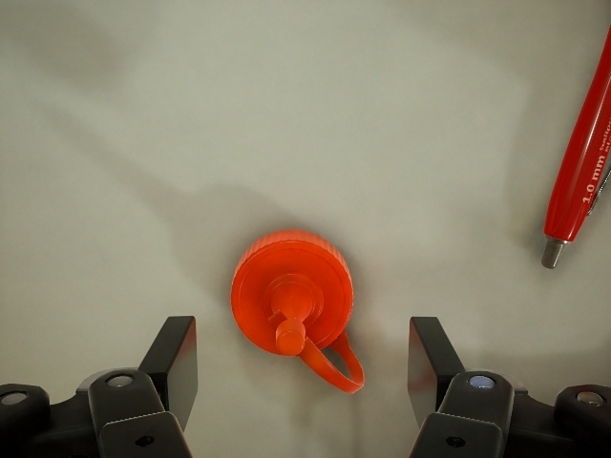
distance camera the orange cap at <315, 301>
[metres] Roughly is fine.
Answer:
0.21m
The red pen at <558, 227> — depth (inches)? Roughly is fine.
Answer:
8in
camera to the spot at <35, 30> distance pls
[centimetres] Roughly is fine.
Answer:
21cm
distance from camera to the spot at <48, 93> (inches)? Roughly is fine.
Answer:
8in
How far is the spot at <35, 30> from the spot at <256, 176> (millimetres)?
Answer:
86mm
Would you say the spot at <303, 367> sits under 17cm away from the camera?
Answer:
No
